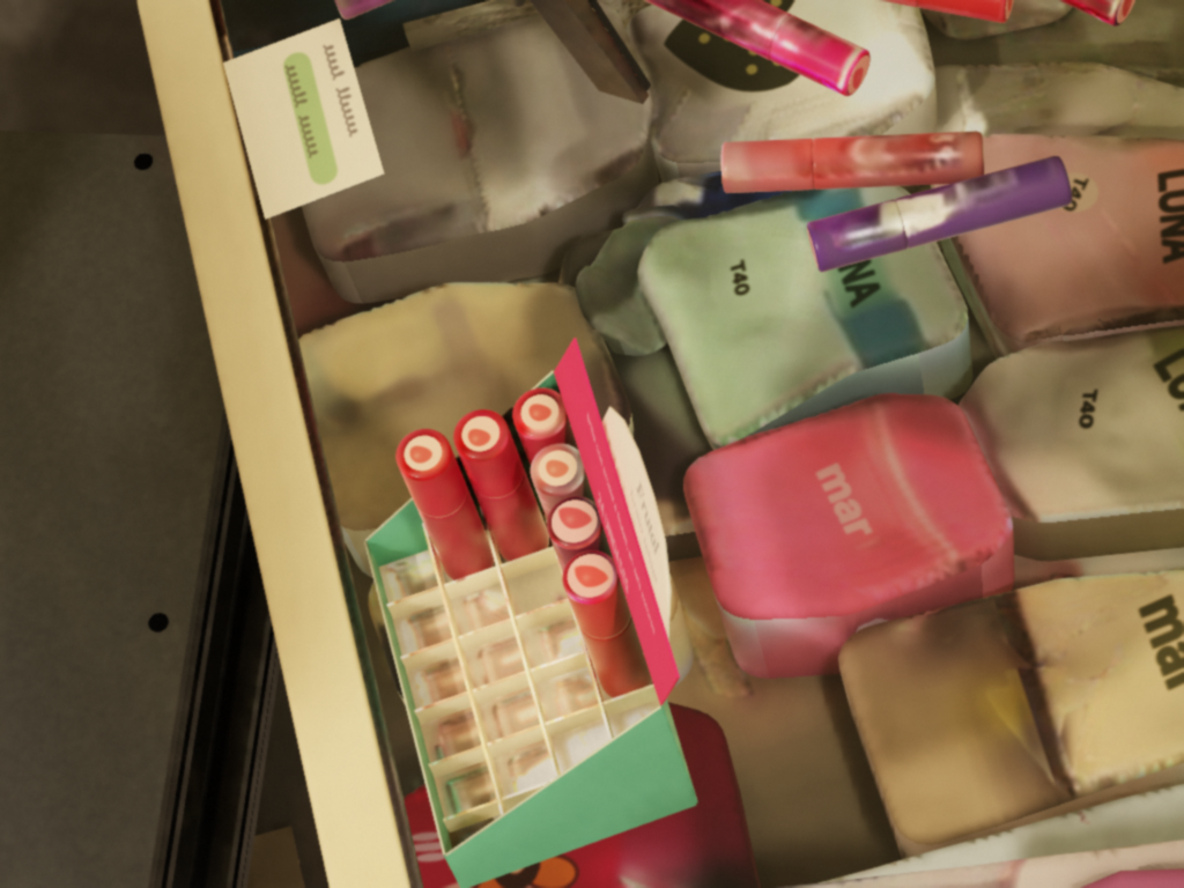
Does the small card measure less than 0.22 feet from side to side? yep
